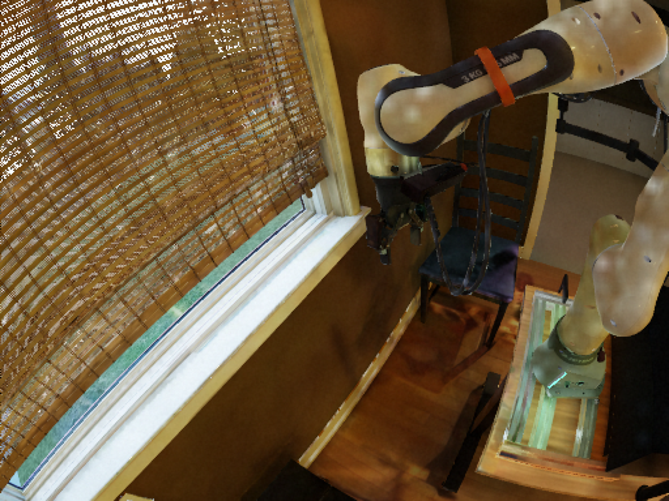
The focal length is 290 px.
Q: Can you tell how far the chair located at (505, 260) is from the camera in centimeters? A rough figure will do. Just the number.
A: 131
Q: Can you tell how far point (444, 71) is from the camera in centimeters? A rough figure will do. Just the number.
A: 26
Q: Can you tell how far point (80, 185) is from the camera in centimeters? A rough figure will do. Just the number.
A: 32
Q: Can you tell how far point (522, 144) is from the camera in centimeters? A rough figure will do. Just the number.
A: 141
